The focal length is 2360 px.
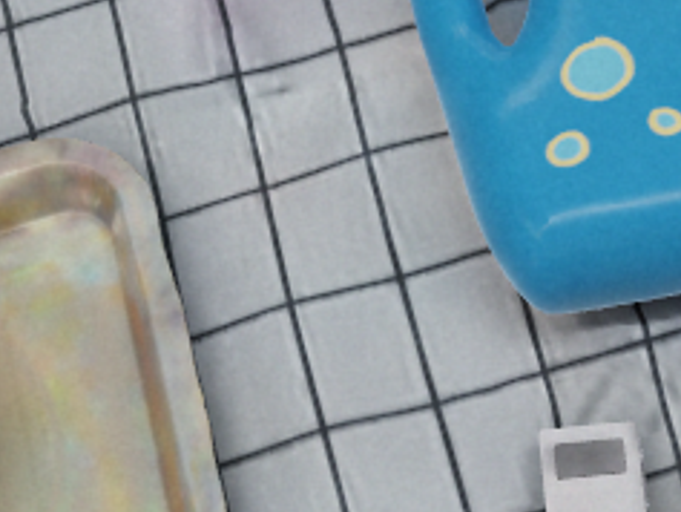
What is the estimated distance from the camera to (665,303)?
0.778 meters

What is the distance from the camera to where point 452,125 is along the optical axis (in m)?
0.773

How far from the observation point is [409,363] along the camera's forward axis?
0.785 m

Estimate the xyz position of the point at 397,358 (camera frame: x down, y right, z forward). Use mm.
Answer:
(34, 19, 786)

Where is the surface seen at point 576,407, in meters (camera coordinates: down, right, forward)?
(0.049, 0.077, 0.768)

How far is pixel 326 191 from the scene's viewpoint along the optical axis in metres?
0.815

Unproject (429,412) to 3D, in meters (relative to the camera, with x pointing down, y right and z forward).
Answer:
(0.051, 0.029, 0.777)

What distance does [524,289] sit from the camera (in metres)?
0.749

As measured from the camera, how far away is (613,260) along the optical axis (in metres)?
0.733

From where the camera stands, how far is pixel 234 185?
2.704 ft

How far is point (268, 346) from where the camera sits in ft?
2.598

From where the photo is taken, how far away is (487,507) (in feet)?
2.483
